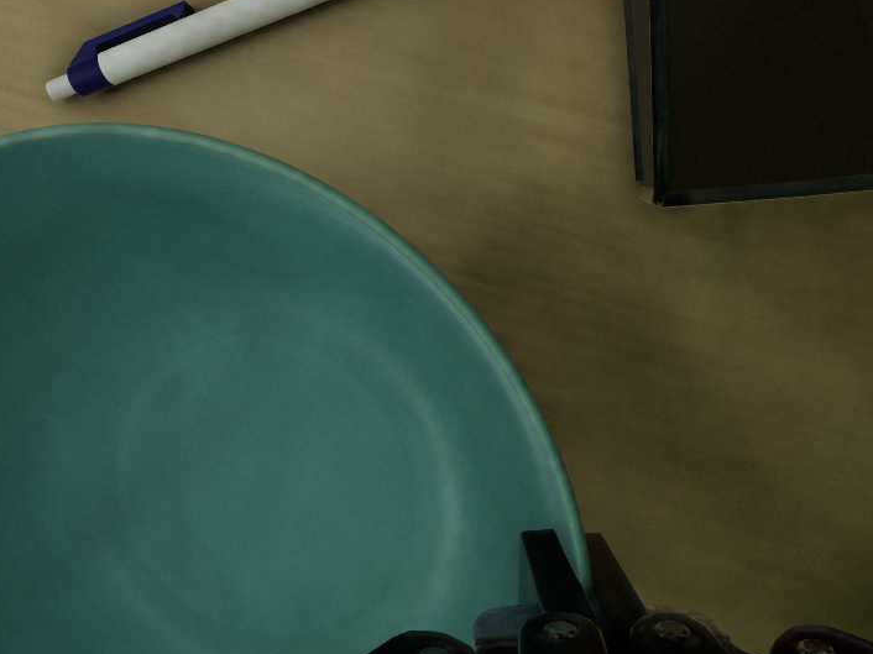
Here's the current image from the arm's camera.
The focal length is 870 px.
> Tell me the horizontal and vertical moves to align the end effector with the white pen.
left 99 millimeters / up 122 millimeters
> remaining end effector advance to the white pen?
roughly 119 millimeters
